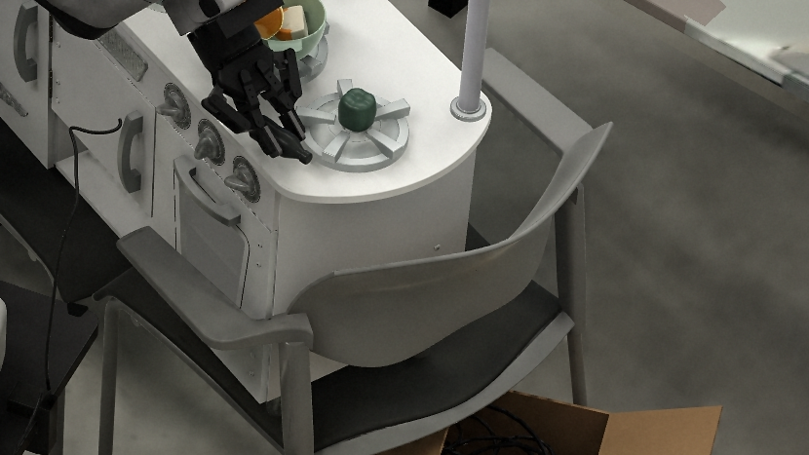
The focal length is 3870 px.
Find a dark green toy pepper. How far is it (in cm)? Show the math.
Pixel: (352, 114)
Endpoints: (357, 87), (357, 131)
Size in pixels = 131 - 87 = 44 px
Actual size ≈ 5.2 cm
Depth = focal length × actual size / size in pixels = 3870 × 5.2 / 44 = 457.4 cm
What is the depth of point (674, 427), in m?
5.007
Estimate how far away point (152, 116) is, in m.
4.715
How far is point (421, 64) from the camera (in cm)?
466.5
